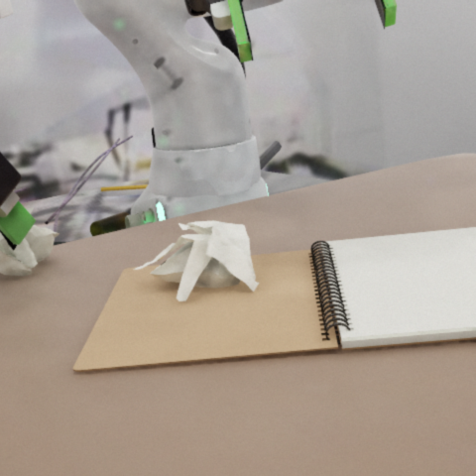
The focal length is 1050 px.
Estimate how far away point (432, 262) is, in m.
0.65
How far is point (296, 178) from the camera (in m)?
1.98
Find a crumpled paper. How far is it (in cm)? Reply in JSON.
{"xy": [204, 254], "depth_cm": 65.6}
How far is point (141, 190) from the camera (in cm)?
204.6
